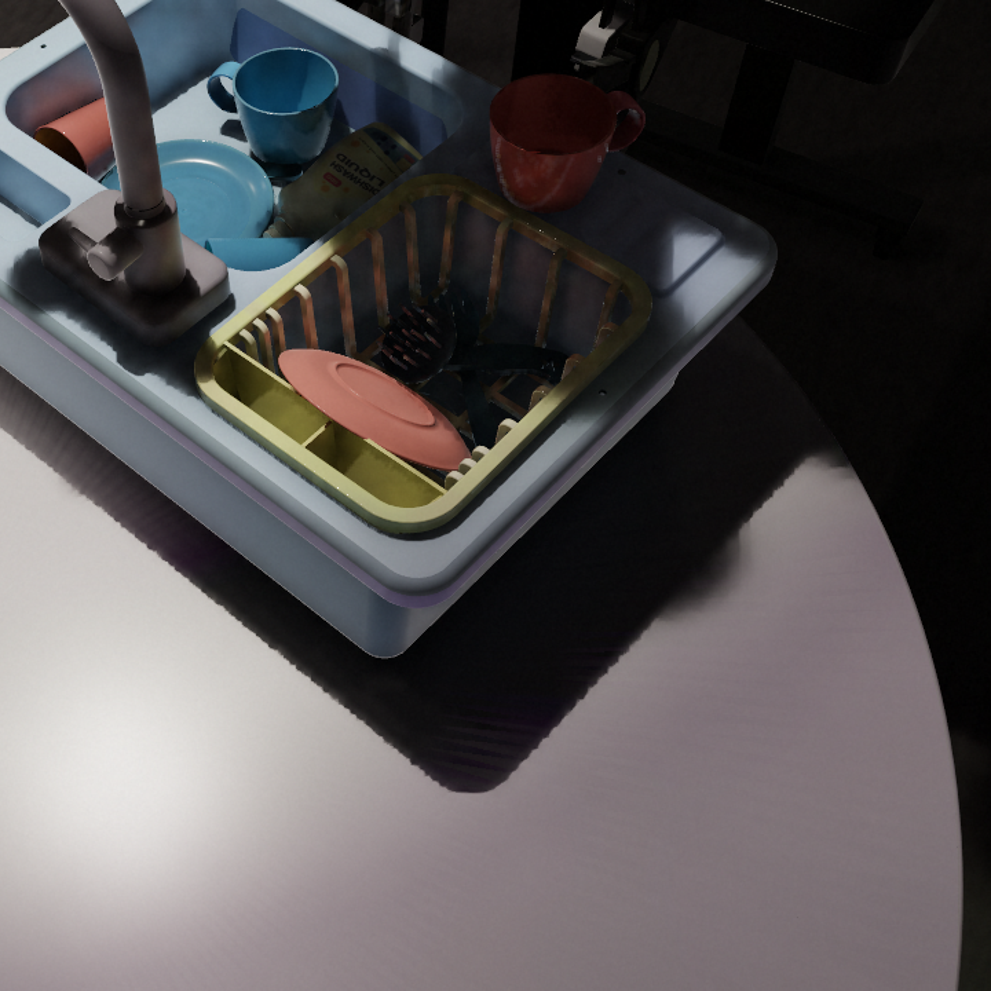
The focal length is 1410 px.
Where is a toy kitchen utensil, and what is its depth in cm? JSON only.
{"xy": [417, 353], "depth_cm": 67.8}
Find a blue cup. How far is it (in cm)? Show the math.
Position in the image: (274, 84)
Edge pixels: (272, 49), (272, 162)
Apparent span = 162 - 49 = 113 px
True span: about 6.3 cm
Depth = focal length * true span / apparent span = 1410 * 6.3 / 113 = 78.6 cm
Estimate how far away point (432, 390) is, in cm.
68.9
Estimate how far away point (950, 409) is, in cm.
205.3
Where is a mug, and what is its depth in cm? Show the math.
Position in the image: (540, 167)
Edge pixels: (501, 190), (594, 84)
Apparent span = sqrt((594 - 501)^2 + (190 - 84)^2) = 141 px
True span: about 6.4 cm
Depth = focal length * true span / apparent span = 1410 * 6.4 / 141 = 64.0 cm
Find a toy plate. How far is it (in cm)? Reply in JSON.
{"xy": [441, 446], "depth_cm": 60.9}
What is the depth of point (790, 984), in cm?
55.3
